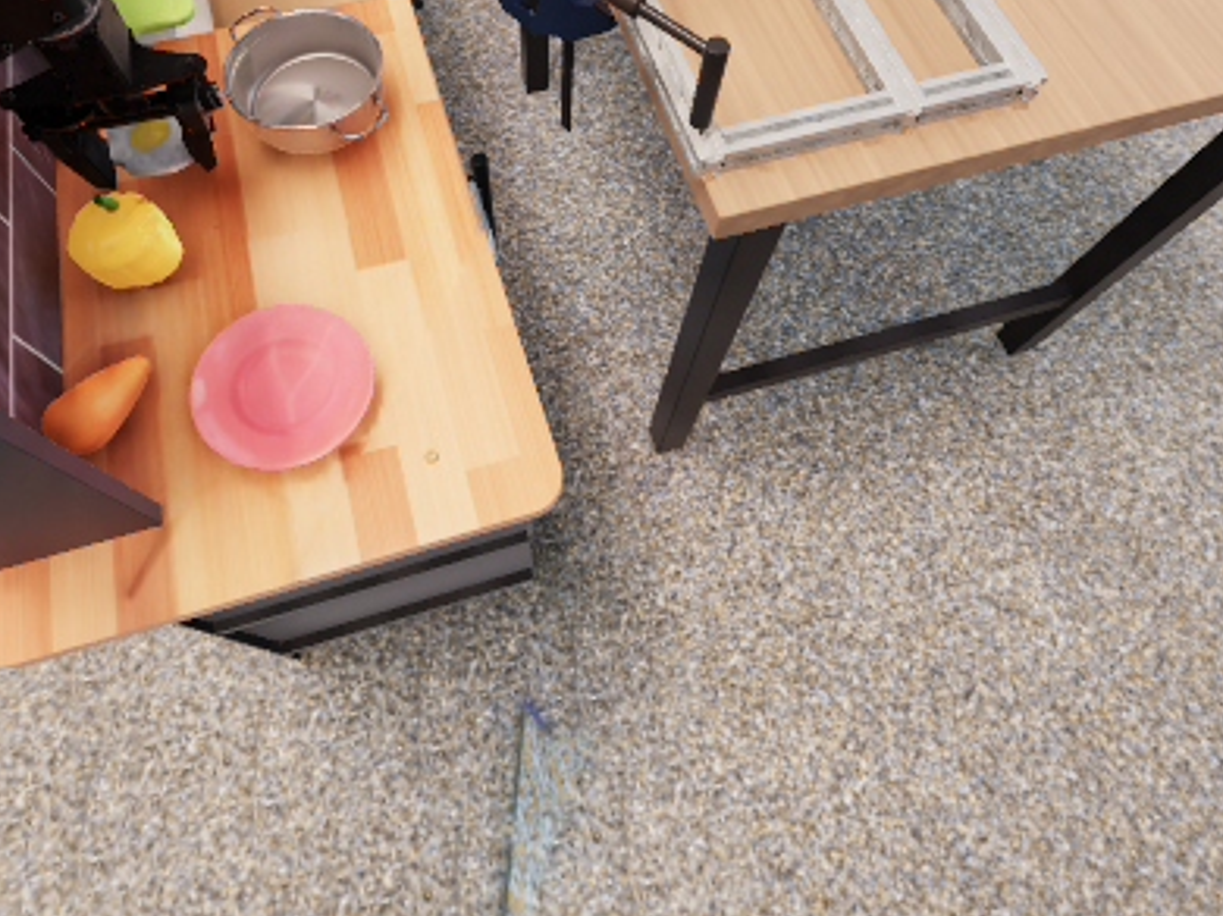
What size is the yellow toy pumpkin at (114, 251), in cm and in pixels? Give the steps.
Real size: about 4.9 cm
Edges: (90, 276), (156, 210)
Size in pixels = sqrt((156 - 90)^2 + (276 - 210)^2) = 93 px
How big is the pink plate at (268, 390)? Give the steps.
Real size: about 9.5 cm
Edges: (192, 387), (373, 387)
Size in pixels = 373 - 192 = 181 px
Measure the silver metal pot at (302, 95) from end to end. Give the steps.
Real size: about 9.9 cm
Edges: (223, 79), (381, 79)
Size in pixels = 381 - 223 = 158 px
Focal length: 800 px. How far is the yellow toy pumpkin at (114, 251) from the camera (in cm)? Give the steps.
Distance from the camera = focal length * real size / size in pixels = 800 * 4.9 / 93 = 42.2 cm
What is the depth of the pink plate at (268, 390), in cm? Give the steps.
Distance from the camera = focal length * real size / size in pixels = 800 * 9.5 / 181 = 42.0 cm
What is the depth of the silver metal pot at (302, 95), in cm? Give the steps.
Distance from the camera = focal length * real size / size in pixels = 800 * 9.9 / 158 = 50.1 cm
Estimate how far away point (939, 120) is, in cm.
51.0
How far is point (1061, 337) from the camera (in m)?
1.037
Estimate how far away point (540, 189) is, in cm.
114.0
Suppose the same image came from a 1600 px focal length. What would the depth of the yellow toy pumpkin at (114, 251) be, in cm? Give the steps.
Distance from the camera = focal length * real size / size in pixels = 1600 * 4.9 / 93 = 84.3 cm
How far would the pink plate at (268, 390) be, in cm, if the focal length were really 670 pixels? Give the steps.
Distance from the camera = focal length * real size / size in pixels = 670 * 9.5 / 181 = 35.2 cm
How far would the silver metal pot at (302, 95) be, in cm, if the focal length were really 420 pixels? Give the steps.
Distance from the camera = focal length * real size / size in pixels = 420 * 9.9 / 158 = 26.3 cm
